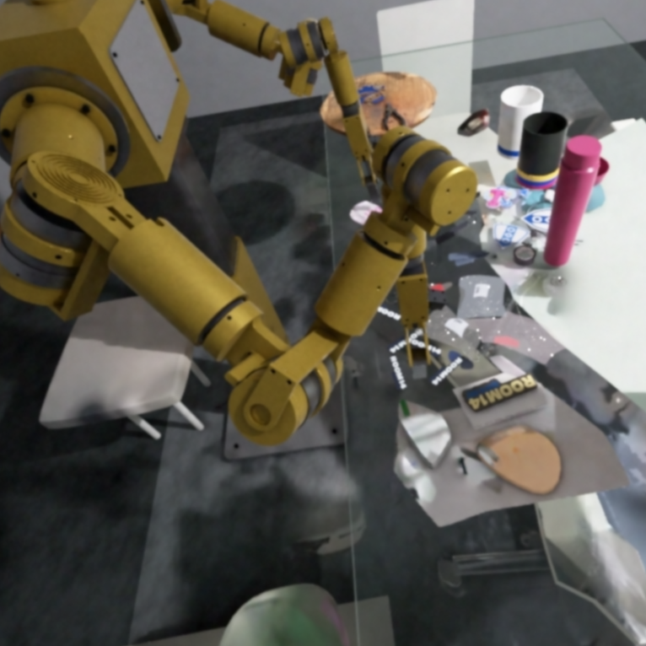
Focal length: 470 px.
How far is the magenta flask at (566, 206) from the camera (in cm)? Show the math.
Real size ≈ 28.0 cm
Opposite edges: (550, 264), (587, 135)
Apparent size = sqrt((587 - 550)^2 + (264 - 135)^2) = 134 px
Depth = focal length * real size / apparent size = 470 * 28.0 / 134 = 98.2 cm
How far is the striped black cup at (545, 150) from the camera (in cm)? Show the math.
Real size ≈ 10.1 cm
Opposite edges: (519, 146), (561, 153)
Apparent size = sqrt((561 - 519)^2 + (153 - 146)^2) = 43 px
Depth = focal length * real size / apparent size = 470 * 10.1 / 43 = 110.4 cm
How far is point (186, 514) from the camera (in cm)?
159.7
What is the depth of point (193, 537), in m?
1.55
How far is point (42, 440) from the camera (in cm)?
183.0
